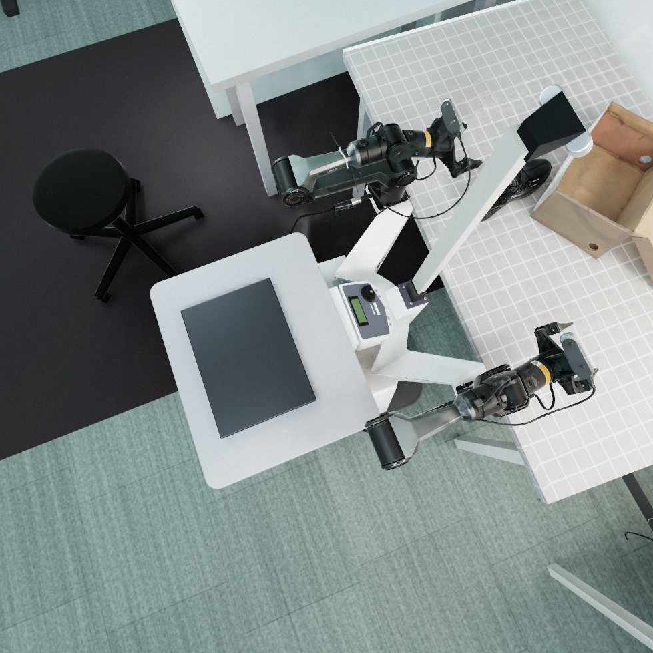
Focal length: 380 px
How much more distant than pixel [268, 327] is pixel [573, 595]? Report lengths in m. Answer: 0.58
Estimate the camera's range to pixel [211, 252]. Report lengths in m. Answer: 1.85
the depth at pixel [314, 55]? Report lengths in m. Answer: 1.22
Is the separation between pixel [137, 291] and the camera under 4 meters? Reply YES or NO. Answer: YES
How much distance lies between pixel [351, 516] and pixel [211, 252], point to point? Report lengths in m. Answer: 1.36
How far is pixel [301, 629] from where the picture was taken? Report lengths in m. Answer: 1.47
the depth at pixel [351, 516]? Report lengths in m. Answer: 1.56
